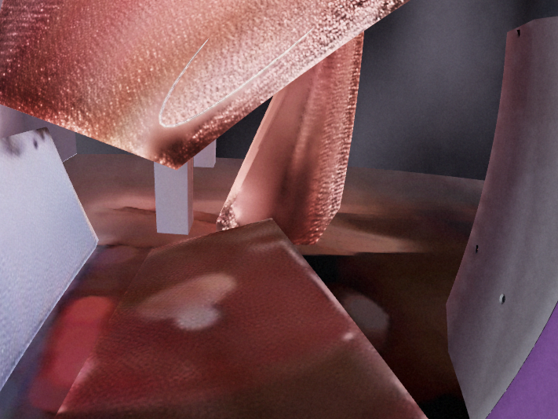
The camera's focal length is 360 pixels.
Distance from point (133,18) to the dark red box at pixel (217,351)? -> 37.9 centimeters
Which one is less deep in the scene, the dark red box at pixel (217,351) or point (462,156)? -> The dark red box at pixel (217,351)
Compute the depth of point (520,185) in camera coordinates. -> 19.3 centimeters
